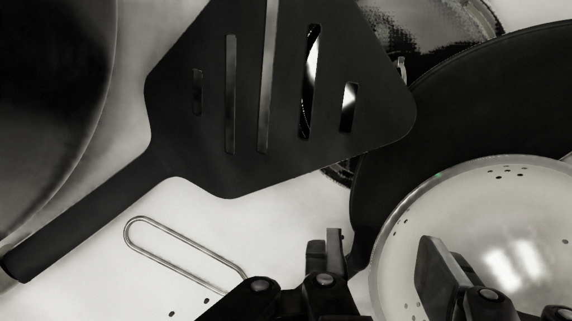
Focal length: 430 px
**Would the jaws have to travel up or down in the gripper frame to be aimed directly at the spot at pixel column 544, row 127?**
up

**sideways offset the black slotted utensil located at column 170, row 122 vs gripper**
left: 0.090m

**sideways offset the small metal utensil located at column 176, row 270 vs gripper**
left: 0.093m

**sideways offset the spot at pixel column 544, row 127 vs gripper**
right: 0.068m

